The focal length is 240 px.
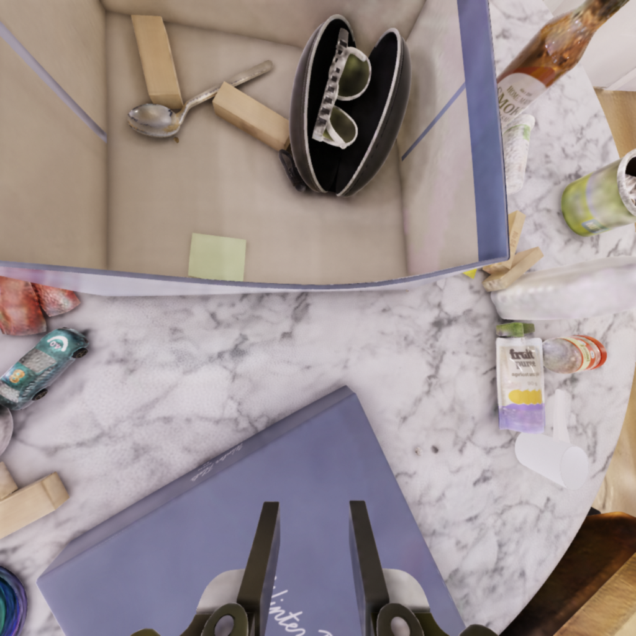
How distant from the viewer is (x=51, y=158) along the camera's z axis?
164mm

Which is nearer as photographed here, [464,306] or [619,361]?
[464,306]

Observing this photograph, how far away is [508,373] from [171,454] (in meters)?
0.370

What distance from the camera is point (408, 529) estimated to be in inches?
9.32

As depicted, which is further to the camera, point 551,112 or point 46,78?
point 551,112

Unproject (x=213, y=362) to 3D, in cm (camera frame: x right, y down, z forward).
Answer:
(-10.1, 4.3, 23.1)

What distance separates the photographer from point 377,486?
232 millimetres

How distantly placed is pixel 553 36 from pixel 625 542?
23.27 inches

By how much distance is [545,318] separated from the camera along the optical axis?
0.836 ft

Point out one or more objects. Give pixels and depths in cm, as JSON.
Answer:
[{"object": "wooden block", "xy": [35, 501], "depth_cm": 18.4}, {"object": "small white container", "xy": [536, 454], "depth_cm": 27.4}, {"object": "glossy disc", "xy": [12, 582], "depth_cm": 18.6}, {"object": "white bottle", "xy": [617, 287], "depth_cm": 20.0}, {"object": "brown sauce bottle", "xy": [527, 79], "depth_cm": 24.2}]

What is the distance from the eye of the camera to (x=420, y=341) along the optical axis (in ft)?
0.925

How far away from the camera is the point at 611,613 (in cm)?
26.4

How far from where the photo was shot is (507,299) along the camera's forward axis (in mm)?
282

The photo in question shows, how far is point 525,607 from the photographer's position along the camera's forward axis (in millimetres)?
298

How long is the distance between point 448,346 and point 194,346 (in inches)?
11.14

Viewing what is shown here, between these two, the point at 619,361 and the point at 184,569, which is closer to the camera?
the point at 184,569

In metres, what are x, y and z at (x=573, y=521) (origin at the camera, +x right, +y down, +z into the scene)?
(0.337, 0.268, 0.316)

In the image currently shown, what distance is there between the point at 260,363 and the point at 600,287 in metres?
0.312
